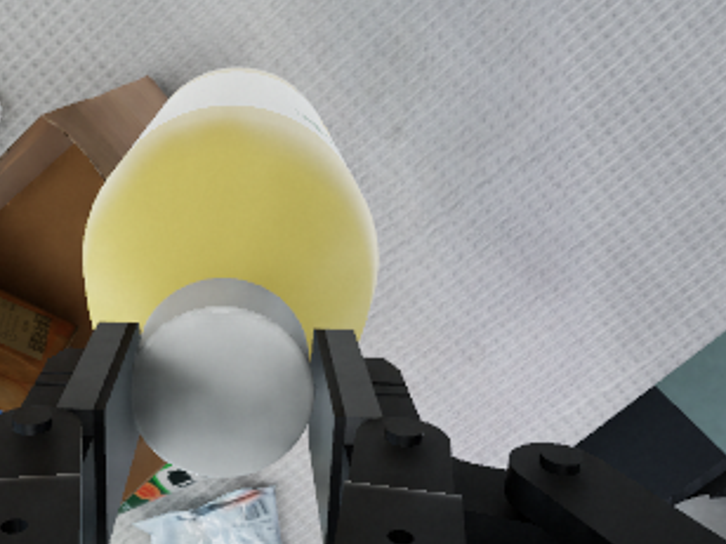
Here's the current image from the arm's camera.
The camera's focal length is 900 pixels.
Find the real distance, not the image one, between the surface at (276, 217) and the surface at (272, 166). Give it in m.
Roughly 0.015 m.
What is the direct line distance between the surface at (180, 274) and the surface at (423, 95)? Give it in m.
Roughly 0.510 m.
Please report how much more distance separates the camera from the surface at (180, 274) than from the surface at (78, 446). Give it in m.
Roughly 0.061 m.
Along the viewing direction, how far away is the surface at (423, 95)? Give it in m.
Roughly 0.654 m.
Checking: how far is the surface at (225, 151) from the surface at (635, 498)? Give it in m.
Roughly 0.113 m.
